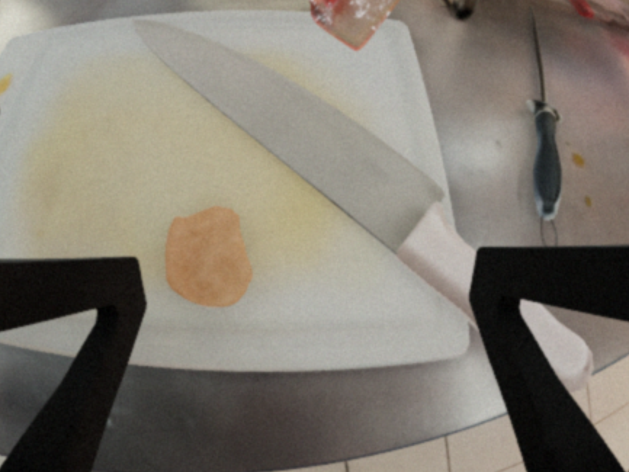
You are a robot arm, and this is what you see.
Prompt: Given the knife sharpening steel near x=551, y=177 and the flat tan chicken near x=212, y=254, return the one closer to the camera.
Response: The flat tan chicken.

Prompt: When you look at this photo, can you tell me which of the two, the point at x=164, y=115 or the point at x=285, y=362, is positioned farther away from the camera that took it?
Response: The point at x=164, y=115.

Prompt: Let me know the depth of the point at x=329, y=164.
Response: 20.0 centimetres.

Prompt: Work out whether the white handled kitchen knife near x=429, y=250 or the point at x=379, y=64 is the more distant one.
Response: The point at x=379, y=64.

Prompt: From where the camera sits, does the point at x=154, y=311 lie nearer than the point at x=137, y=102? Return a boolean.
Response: True

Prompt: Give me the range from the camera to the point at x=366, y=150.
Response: 20.5 centimetres.

